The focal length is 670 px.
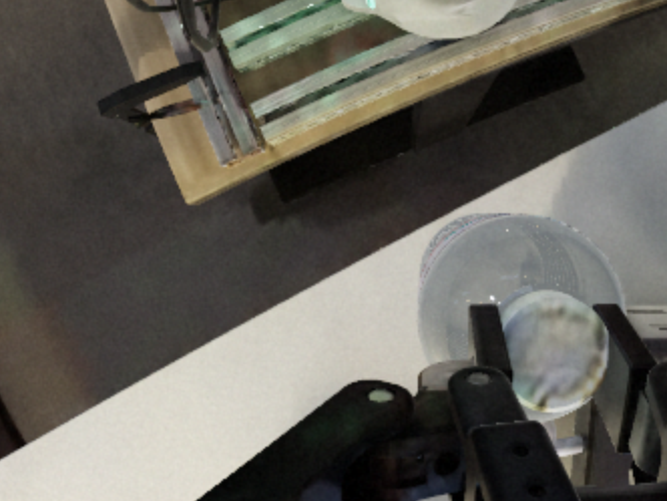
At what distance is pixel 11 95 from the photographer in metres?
1.378

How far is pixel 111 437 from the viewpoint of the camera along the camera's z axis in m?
0.598

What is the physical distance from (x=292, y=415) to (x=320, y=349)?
0.216ft

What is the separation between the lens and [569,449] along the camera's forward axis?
14.23 inches

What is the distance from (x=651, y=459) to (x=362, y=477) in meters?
0.057

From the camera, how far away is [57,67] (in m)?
1.364

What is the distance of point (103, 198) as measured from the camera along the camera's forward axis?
1363 millimetres

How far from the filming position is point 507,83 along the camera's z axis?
4.073 feet

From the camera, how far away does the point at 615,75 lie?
1.251 metres

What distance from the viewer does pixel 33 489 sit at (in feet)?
2.003

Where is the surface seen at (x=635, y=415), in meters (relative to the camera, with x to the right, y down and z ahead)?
(0.062, 0.034, 0.125)

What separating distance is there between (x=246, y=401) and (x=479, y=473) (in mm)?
513

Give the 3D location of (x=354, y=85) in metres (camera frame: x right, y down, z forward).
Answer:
(0.017, -0.144, 0.572)

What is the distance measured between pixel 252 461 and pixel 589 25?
1.987ft

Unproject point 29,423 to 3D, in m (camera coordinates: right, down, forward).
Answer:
(-0.711, 0.386, 1.404)

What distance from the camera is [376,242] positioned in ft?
4.301
